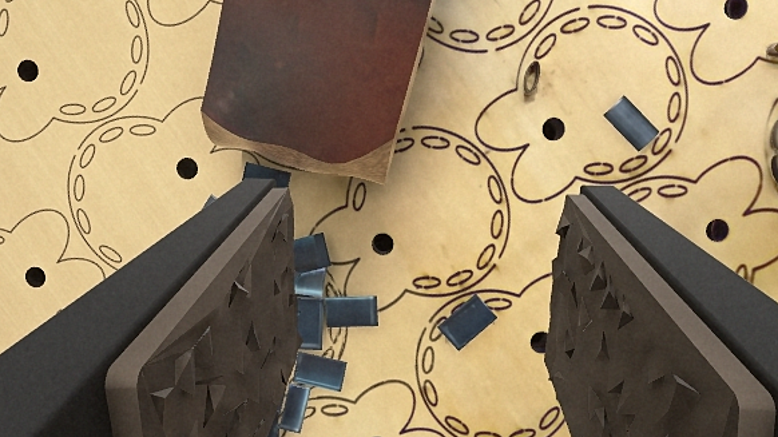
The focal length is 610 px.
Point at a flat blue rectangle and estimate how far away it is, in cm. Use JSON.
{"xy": [468, 324], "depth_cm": 29.5}
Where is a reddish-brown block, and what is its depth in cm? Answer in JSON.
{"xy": [325, 7], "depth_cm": 21.7}
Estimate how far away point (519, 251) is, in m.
0.29
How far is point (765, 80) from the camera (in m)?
0.28
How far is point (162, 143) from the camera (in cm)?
29.6
